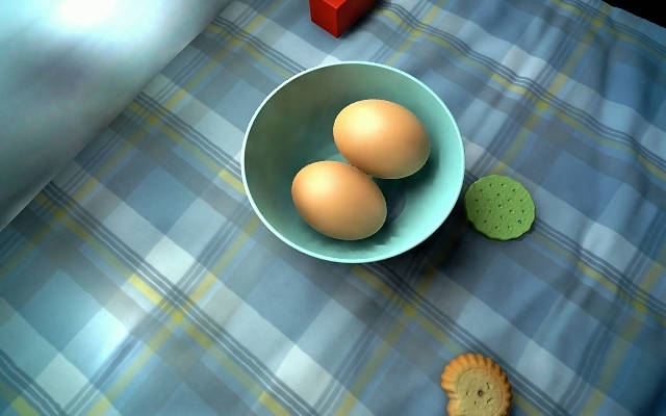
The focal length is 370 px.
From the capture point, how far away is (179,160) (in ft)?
0.862

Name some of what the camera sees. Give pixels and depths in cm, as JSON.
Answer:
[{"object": "round cookie", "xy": [476, 387], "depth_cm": 19.9}, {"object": "green cookie", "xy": [491, 203], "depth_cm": 23.9}, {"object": "brown egg", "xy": [372, 131], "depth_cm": 20.0}]

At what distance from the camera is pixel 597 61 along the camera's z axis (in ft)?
0.909

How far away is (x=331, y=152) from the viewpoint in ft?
0.843

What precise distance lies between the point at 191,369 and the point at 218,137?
0.154m

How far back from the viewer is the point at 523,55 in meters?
0.281

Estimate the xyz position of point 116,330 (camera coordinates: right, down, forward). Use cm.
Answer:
(-13.3, 7.5, 22.7)

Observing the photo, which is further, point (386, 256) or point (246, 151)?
point (246, 151)

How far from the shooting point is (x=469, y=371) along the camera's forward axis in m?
0.202

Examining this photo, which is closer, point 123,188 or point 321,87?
point 321,87

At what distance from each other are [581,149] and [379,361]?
0.199 m

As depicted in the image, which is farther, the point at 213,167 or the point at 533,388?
the point at 213,167

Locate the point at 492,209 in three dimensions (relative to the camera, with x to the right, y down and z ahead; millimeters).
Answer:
(102, 1, 237)

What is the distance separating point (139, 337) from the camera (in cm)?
22.3

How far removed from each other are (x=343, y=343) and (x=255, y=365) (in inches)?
2.10

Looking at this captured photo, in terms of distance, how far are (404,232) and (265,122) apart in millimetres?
104

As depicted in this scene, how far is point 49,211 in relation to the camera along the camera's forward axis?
0.829 ft

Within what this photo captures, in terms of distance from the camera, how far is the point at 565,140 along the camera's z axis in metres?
0.259
